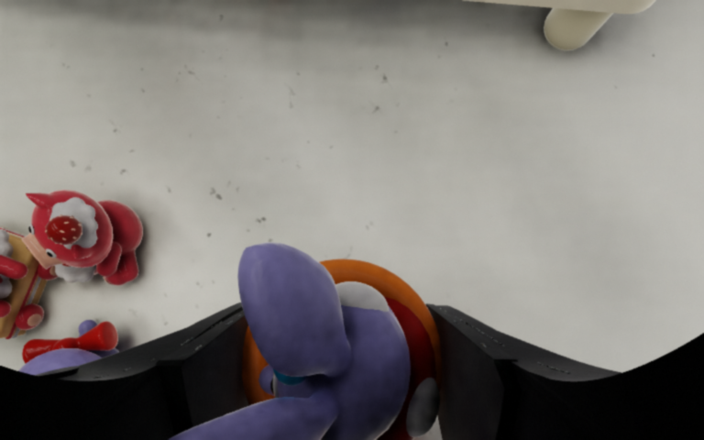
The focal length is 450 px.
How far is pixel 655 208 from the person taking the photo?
232mm

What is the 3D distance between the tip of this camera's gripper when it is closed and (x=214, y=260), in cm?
12.1

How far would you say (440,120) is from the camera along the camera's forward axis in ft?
0.795

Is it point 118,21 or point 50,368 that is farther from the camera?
point 118,21

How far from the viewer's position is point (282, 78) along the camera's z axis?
0.249 meters

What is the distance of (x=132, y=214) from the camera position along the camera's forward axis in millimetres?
229

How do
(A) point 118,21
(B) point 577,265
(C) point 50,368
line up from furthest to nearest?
(A) point 118,21 → (B) point 577,265 → (C) point 50,368

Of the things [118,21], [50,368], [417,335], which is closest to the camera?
[417,335]

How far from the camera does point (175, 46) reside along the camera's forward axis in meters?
0.253

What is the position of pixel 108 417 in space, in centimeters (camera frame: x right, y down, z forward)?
(-3.5, 2.8, 6.4)

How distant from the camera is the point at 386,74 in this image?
247 millimetres

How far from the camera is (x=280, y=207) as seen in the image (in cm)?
23.9

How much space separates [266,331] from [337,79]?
20.3 centimetres

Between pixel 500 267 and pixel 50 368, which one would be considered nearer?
pixel 50 368

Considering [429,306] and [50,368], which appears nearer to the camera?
[429,306]

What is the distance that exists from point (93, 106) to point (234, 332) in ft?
0.660

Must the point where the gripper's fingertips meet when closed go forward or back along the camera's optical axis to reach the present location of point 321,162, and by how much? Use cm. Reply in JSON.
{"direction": "forward", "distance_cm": 10.4}

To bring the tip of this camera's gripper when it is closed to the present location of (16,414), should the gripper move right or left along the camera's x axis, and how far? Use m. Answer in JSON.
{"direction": "left", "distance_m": 0.032}

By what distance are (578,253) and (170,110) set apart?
231 mm

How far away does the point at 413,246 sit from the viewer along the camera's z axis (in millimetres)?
234

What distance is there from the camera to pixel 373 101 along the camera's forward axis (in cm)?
24.5

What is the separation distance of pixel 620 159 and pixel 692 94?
5.4 cm

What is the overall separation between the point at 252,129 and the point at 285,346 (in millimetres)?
194

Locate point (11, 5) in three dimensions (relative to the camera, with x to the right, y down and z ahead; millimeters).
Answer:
(-197, -124, 260)

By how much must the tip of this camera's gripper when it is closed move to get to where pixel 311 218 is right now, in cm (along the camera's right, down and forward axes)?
(-1.8, -2.6, 10.0)

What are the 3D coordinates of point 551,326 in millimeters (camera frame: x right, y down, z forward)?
(100, 54, 226)

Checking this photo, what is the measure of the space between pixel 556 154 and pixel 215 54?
0.194m
